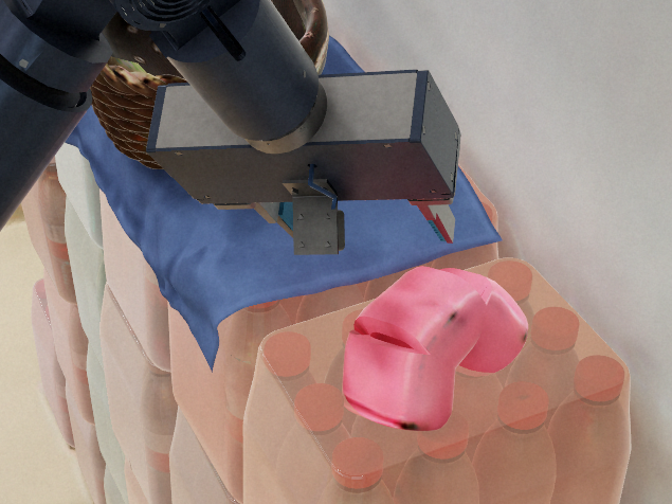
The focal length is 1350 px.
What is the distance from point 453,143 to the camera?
76.4 centimetres

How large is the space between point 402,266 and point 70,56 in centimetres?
43.8

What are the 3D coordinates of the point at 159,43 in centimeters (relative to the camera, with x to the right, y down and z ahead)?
(-8.4, -9.9, 64.7)

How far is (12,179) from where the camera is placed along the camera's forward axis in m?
0.661

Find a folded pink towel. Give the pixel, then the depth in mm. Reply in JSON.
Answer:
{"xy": [398, 362], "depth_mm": 873}

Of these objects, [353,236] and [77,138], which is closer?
[353,236]

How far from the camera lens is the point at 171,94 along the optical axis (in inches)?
30.16

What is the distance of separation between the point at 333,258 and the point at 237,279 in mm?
73

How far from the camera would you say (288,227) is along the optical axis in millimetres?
874

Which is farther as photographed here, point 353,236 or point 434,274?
point 353,236

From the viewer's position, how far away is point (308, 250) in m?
0.783

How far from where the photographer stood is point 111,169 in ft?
3.970

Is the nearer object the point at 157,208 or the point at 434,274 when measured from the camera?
the point at 434,274

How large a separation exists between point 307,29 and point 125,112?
163 millimetres

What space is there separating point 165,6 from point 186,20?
0.058ft

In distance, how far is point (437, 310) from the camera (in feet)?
2.906

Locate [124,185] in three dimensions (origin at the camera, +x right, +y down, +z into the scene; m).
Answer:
(-0.185, -0.058, 1.187)

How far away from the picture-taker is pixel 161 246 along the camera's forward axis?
108.7 centimetres
